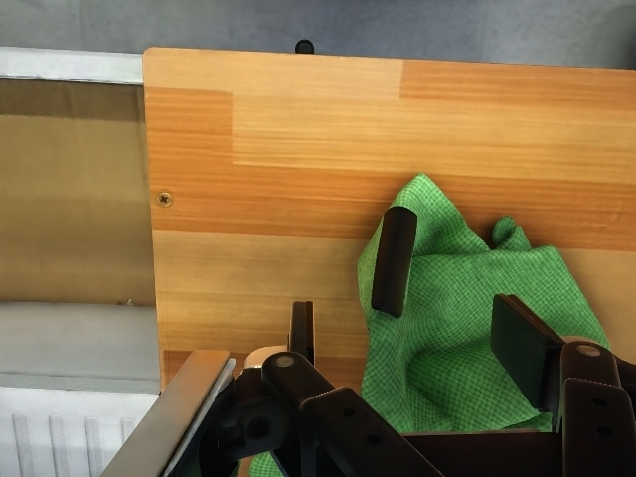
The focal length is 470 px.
Question: Give the depth of pixel x=475, y=355 relative to the camera.
A: 117.0 centimetres B: 18.9 centimetres C: 34.7 centimetres D: 63.7 centimetres
Answer: B: 18.9 centimetres

Question: Between pixel x=525, y=319 and pixel x=471, y=116, which is at greater depth?
A: pixel x=471, y=116 B: pixel x=525, y=319
Answer: A: pixel x=471, y=116

Question: please estimate depth for pixel x=141, y=176
A: 29.0 centimetres B: 20.3 centimetres
Answer: A: 29.0 centimetres

Question: Determine whether pixel x=6, y=438 or pixel x=485, y=371 is closer to the camera.
A: pixel x=6, y=438 B: pixel x=485, y=371
Answer: B: pixel x=485, y=371

